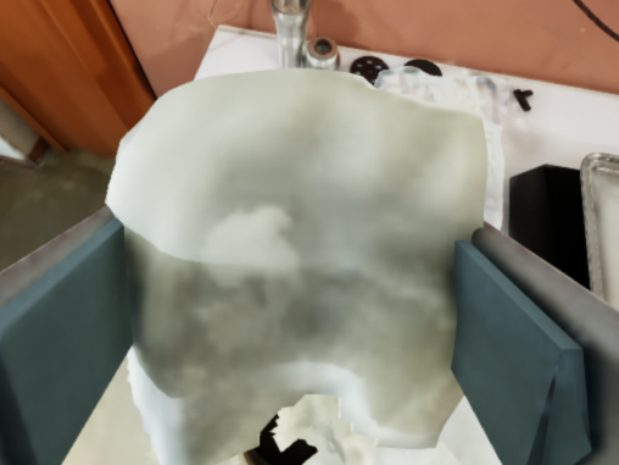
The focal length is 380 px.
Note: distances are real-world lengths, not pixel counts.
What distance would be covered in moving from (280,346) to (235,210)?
0.028 metres

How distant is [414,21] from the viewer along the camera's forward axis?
1.850ft

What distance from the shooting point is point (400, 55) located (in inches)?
24.68

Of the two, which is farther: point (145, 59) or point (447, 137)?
point (145, 59)

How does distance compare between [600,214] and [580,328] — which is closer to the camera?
[580,328]

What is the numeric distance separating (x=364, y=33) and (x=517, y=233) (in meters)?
0.384

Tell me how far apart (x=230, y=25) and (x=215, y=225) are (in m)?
0.698

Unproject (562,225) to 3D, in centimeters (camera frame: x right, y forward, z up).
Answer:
(26.8, 42.0, 1.0)

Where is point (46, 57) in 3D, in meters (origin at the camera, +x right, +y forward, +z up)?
(-0.756, 1.001, 0.502)

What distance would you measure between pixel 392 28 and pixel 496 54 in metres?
0.166

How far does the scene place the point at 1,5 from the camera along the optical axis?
848 mm

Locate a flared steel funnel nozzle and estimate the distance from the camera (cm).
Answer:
(284, 15), 48.7 cm

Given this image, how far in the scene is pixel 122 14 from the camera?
65.7cm

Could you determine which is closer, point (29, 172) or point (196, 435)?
point (196, 435)

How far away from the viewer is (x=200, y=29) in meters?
0.657

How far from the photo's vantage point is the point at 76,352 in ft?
0.159

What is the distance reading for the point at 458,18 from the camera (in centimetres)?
54.8

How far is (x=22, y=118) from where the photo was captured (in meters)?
1.342
